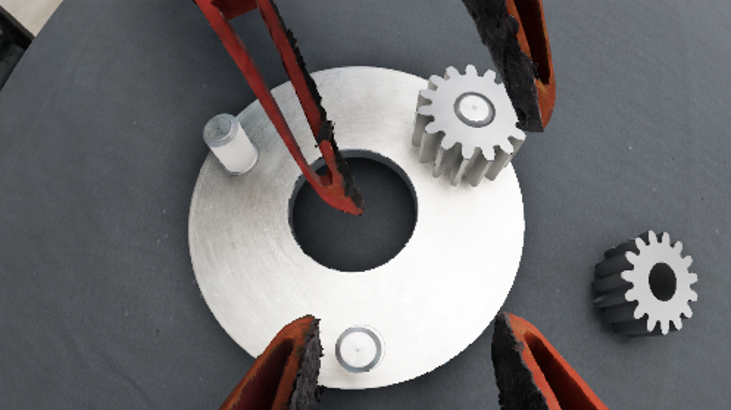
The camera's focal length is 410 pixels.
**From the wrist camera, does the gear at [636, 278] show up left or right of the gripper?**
right

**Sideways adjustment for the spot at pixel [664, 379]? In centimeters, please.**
right: 12.2

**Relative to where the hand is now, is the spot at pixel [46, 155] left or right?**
left

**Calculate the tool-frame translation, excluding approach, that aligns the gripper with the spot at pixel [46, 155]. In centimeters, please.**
left: 19.9 and up: 3.9

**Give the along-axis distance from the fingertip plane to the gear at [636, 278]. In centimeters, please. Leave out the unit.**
3.8

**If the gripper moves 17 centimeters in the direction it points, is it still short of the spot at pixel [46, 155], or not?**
No

